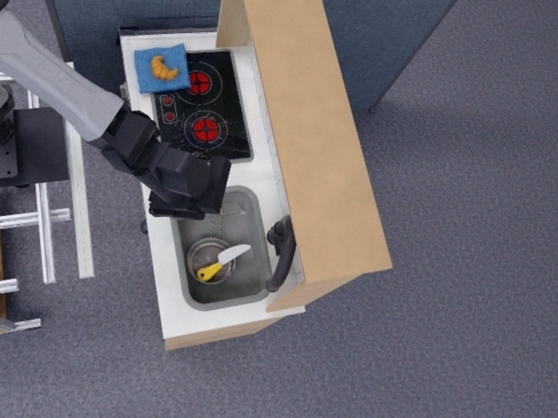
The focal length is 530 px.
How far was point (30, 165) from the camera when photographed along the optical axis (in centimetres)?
102.6

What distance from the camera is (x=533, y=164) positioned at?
2076 mm

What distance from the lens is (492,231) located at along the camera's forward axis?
1.95 m

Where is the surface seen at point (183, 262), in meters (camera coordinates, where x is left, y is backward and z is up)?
(0.187, -1.032, -0.105)

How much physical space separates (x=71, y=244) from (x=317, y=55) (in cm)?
117.7

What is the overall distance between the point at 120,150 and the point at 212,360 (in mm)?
1030

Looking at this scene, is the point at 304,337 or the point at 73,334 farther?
the point at 304,337

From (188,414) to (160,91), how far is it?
950 millimetres

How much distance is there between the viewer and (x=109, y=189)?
5.584 ft

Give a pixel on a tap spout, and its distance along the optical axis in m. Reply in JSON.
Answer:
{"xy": [289, 242], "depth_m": 0.891}

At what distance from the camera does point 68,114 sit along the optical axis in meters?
0.71

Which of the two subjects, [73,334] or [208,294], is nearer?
[208,294]

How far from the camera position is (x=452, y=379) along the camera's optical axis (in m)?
1.74

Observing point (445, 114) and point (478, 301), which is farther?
point (445, 114)

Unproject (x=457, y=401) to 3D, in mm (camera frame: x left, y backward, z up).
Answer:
(-581, -1721, -629)

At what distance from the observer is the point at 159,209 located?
2.967 feet

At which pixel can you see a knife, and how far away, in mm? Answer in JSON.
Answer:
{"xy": [224, 257], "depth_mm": 1095}

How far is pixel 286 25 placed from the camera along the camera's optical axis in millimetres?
734

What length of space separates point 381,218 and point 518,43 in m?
1.06

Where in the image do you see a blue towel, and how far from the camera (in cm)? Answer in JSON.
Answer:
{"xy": [177, 60], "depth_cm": 115.1}
